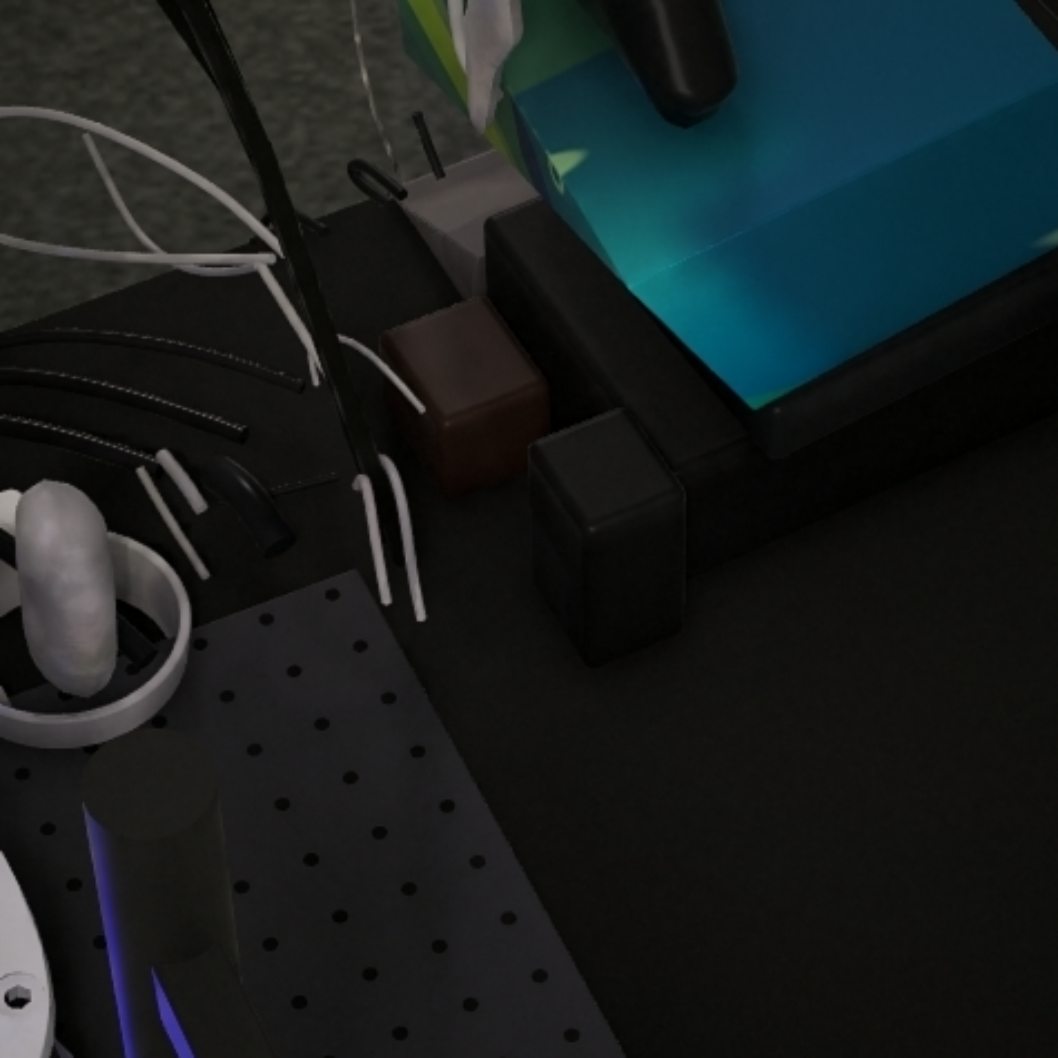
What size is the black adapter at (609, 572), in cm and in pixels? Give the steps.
Physical size ≈ 9.2 cm
Endpoints: (604, 412), (613, 661)
Size in pixels = sqrt((613 - 604)^2 + (661 - 412)^2) = 249 px
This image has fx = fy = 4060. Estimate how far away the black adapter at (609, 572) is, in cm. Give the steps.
Depth = focal length * physical size / size in pixels = 4060 * 9.2 / 249 = 150.0 cm
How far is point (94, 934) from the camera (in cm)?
136.5
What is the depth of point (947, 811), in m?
1.42
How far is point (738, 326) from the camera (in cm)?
136.5
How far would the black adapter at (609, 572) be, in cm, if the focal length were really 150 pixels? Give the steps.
Depth = focal length * physical size / size in pixels = 150 * 9.2 / 249 = 5.5 cm
